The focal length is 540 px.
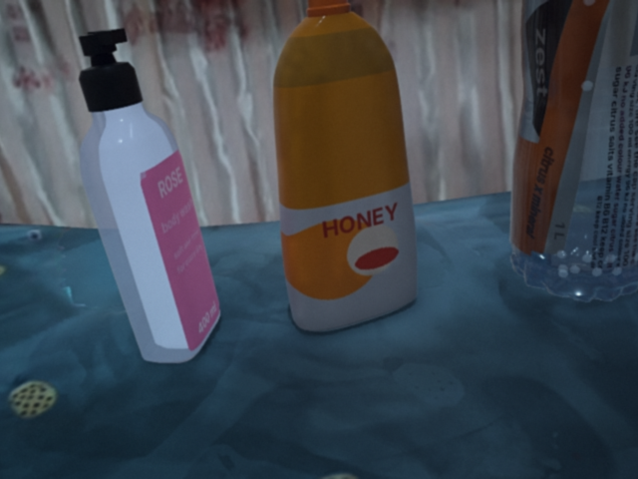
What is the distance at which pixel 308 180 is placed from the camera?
32.4cm

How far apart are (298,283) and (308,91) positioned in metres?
0.123

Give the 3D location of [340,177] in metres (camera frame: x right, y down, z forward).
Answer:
(0.013, -0.038, 0.328)

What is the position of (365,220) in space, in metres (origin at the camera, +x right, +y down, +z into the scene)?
(0.030, -0.012, 0.345)

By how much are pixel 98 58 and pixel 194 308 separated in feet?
0.530

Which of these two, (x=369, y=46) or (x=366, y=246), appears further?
(x=366, y=246)

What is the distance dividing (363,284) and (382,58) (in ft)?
0.472

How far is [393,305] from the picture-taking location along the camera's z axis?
379 millimetres

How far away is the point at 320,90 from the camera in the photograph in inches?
12.07

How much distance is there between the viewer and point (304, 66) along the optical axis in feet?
0.990

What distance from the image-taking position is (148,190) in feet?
1.004

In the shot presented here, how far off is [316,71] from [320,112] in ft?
0.074

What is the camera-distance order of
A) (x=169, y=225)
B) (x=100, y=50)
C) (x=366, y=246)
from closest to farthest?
(x=100, y=50), (x=169, y=225), (x=366, y=246)

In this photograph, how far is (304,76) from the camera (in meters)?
0.303

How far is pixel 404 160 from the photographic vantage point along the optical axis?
13.67 inches

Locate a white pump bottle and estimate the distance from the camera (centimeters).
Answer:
[159, 208], 31.5 centimeters

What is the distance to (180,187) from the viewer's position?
0.342 metres

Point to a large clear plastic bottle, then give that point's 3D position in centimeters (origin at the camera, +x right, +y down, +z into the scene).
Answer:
[592,126], at (14.1, -5.8, 28.2)

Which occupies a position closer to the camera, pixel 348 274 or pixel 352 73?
pixel 352 73

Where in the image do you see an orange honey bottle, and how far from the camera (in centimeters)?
(370,194), 34.0 centimeters
